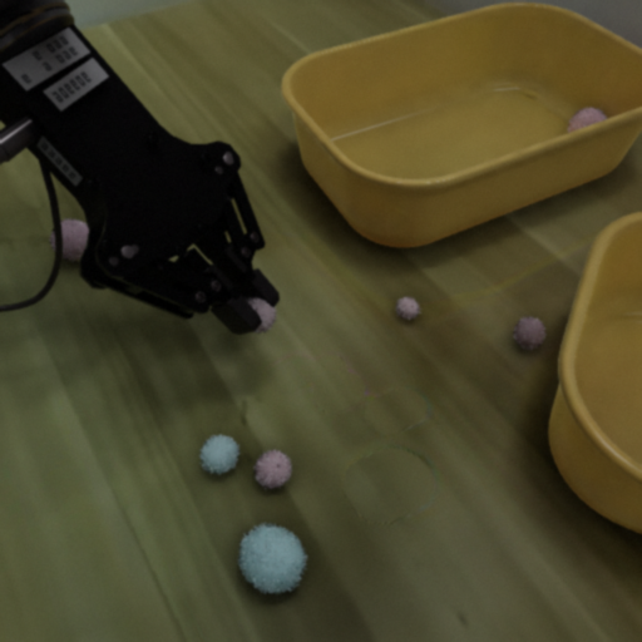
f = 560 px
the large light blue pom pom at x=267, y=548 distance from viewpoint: 232 mm
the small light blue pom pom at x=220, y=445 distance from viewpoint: 269 mm
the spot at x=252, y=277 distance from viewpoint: 271 mm
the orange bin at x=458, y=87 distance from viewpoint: 474 mm
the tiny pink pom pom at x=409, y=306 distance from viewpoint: 329 mm
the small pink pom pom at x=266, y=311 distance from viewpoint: 273 mm
